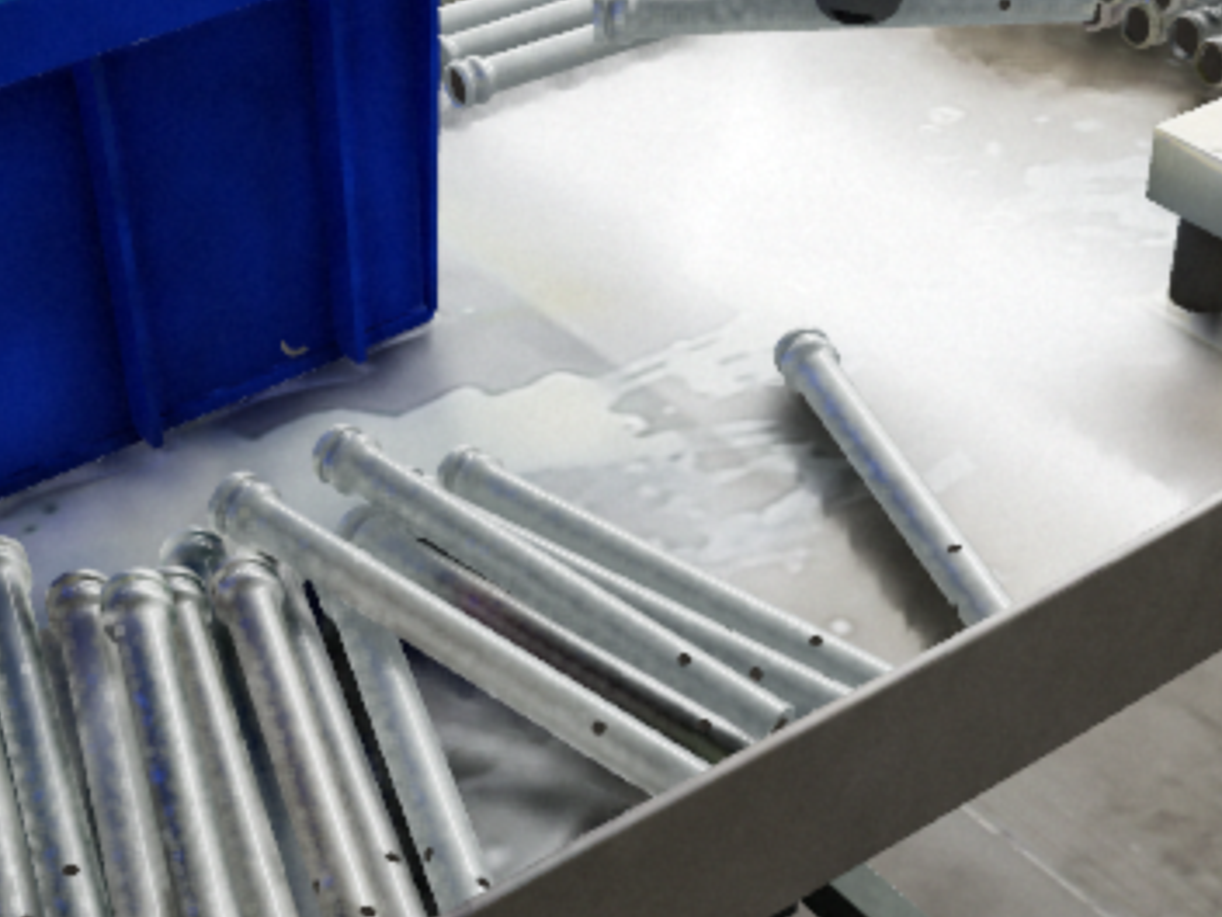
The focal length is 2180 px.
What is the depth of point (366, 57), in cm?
51.9
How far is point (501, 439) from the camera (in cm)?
53.1
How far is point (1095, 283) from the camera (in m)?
0.573
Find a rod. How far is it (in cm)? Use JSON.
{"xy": [151, 609], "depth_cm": 43.4}
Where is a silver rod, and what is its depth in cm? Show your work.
Location: (612, 15)
Edges: (593, 16), (1096, 4)
Span in the image = sqrt((1096 - 593)^2 + (16 - 4)^2) = 503 px
Actual span: about 12.7 cm
Distance from the camera = focal length * actual span / span in the image = 2180 * 12.7 / 503 = 55.0 cm
